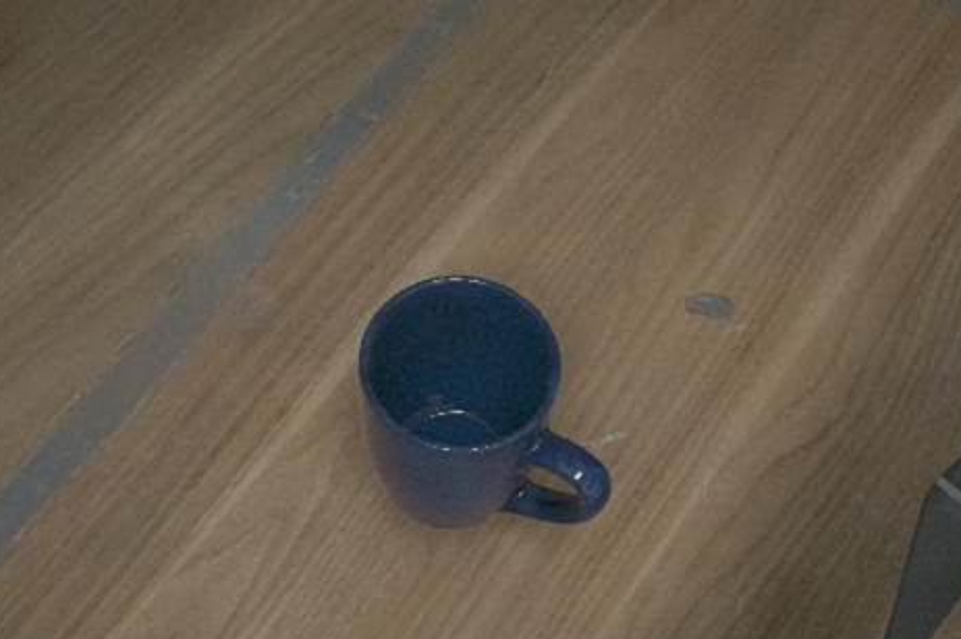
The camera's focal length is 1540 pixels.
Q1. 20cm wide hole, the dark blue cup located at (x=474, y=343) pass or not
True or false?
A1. true

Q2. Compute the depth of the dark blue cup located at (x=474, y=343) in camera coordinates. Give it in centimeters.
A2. 69.5

